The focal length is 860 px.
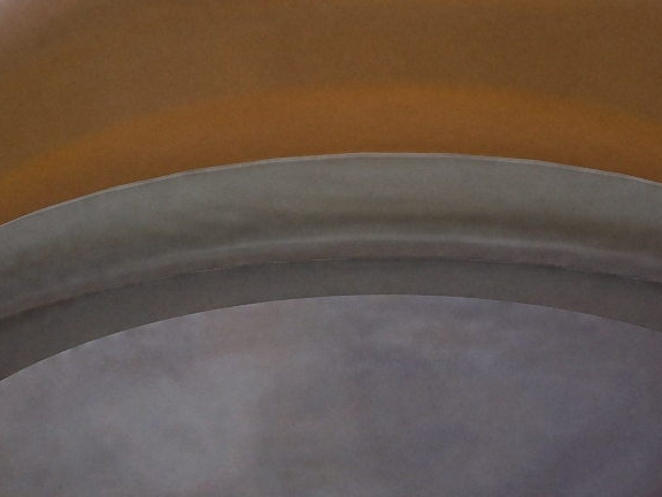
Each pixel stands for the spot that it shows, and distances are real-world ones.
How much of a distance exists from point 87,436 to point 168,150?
0.039 feet

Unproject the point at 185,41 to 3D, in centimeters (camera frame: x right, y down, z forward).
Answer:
(-0.5, -0.8, 3.2)

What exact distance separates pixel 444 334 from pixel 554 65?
1.0 cm

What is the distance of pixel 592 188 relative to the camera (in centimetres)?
2.4

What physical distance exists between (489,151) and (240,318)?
10 mm

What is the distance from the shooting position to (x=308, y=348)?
0.099 feet

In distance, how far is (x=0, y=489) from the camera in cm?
3.6

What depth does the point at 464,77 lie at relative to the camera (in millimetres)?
30

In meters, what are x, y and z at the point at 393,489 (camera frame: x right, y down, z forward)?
(0.003, 0.010, 0.035)

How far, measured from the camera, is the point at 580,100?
0.099 ft

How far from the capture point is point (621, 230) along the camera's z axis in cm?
2.3

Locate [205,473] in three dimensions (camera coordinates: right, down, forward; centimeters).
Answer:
(-0.5, 0.9, 3.5)

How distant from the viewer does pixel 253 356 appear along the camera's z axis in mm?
31

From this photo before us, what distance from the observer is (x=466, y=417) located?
0.03 meters

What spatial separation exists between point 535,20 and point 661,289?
1.1 cm

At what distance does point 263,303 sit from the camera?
0.03 metres
